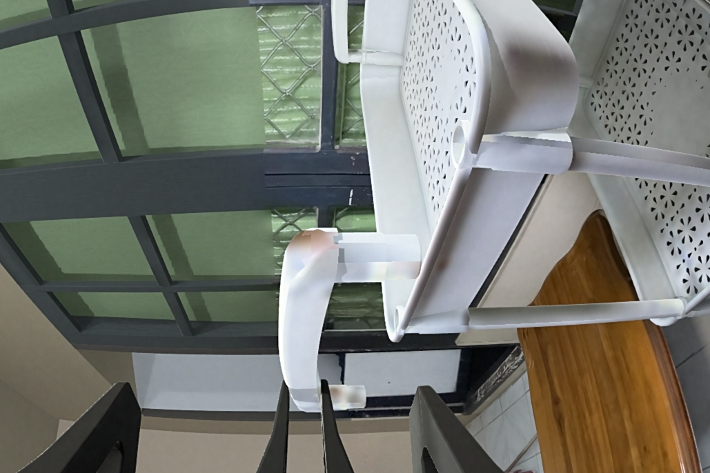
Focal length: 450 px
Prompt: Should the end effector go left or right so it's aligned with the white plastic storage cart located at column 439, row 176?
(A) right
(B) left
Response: A

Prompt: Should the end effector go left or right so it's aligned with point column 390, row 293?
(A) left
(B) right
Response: B

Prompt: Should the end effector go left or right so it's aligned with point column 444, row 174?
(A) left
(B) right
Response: B

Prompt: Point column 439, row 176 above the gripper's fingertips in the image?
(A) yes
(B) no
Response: A

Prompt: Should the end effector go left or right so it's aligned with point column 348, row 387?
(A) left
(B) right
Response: B

